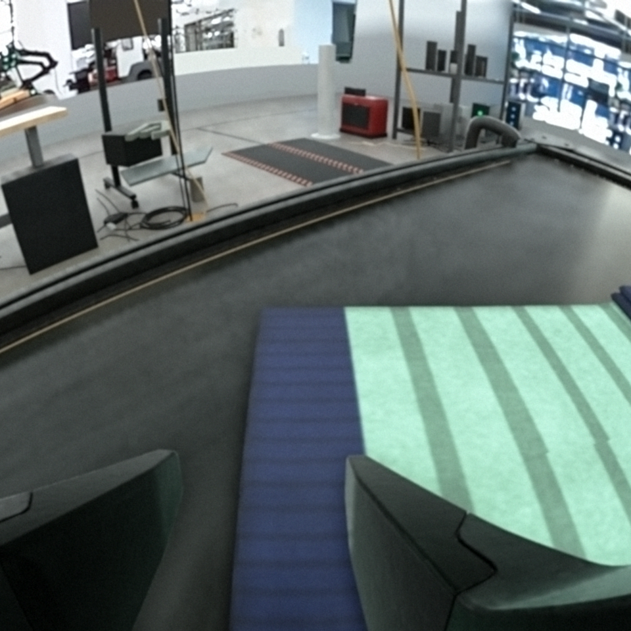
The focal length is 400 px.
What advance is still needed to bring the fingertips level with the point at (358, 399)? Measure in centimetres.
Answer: 3.9 centimetres
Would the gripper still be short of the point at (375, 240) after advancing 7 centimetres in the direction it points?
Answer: yes
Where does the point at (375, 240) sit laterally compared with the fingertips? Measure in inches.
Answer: right 1.9 inches
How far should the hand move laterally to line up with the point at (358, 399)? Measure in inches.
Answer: right 1.0 inches
